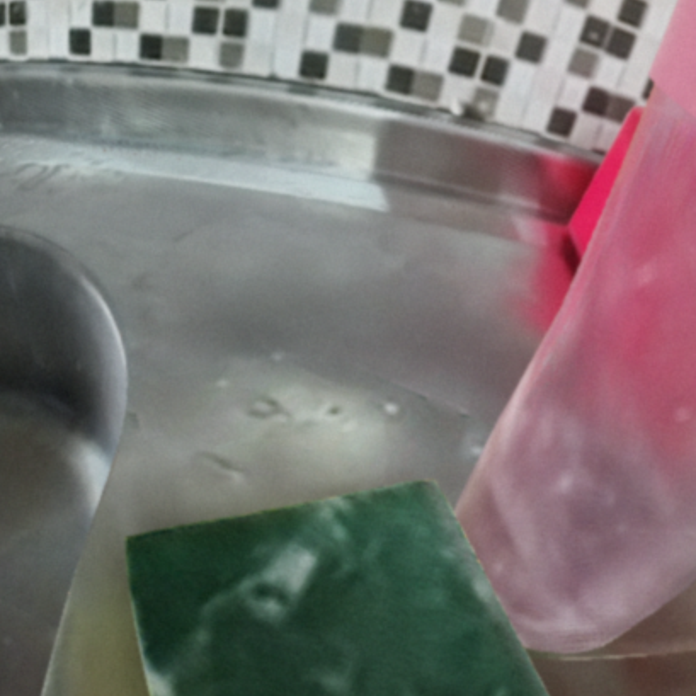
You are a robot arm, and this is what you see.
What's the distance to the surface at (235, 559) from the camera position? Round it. 11cm or so.
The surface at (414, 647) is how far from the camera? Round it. Close to 10cm.
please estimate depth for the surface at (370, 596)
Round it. Depth: 11cm.
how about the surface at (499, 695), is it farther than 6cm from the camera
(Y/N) Y
